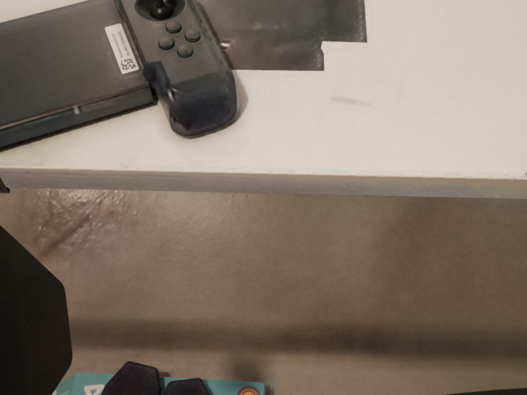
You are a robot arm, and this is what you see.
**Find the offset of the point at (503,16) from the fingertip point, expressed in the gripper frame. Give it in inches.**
5.1 to the right, 1.2 up, 15.1 forward

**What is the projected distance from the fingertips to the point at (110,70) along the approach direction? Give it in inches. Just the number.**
12.6

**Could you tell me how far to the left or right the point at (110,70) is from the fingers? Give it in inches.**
4.6 to the left

